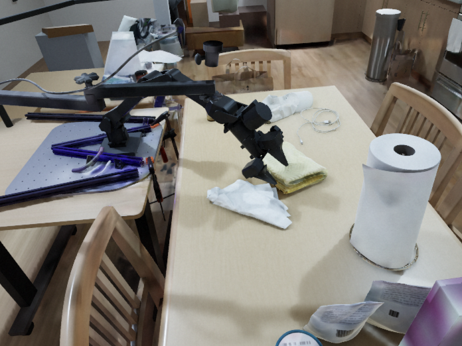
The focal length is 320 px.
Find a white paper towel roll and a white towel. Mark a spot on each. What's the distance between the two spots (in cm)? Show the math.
White paper towel roll: at (409, 185), depth ≈ 64.0 cm
White towel: at (243, 193), depth ≈ 98.8 cm
Offset in the image plane ≈ 33.4 cm
Depth offset = 98.8 − 64.0 = 34.8 cm
Total distance = √(offset in the image plane² + depth offset²) = √(33.4² + 34.8²) = 48.2 cm
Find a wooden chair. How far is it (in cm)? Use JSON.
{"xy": [423, 107], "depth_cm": 125.1}
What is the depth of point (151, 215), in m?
1.27
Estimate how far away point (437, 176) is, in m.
1.13
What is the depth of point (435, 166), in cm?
63.5
